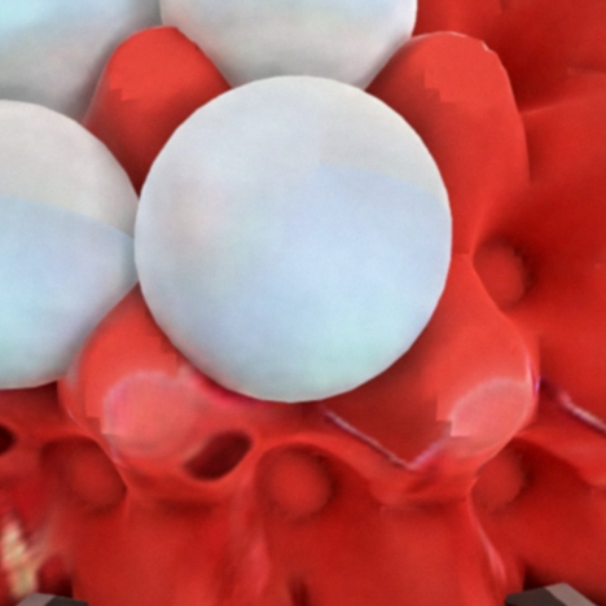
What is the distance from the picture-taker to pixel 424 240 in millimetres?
52

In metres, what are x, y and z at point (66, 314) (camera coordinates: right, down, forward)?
(-0.030, 0.001, 0.059)

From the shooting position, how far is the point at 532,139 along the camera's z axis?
0.091 meters

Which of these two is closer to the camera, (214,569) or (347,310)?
(347,310)

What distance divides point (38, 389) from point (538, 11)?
0.132m

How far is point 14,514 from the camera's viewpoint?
0.082 meters

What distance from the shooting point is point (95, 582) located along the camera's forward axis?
7.4 centimetres

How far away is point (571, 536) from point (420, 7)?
112 millimetres

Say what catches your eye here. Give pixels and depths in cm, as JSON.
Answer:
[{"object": "white egg", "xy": [348, 272], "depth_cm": 4.8}]

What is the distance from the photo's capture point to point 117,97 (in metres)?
0.066

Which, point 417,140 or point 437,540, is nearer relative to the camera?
point 417,140

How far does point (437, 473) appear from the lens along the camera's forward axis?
0.230 feet

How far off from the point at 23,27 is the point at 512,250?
10.6 cm

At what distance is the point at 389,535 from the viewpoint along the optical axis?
79 mm

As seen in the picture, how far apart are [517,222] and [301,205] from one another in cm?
7.4

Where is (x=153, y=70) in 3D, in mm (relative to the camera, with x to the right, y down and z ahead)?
(-22, -34, 65)

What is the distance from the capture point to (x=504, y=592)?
73mm
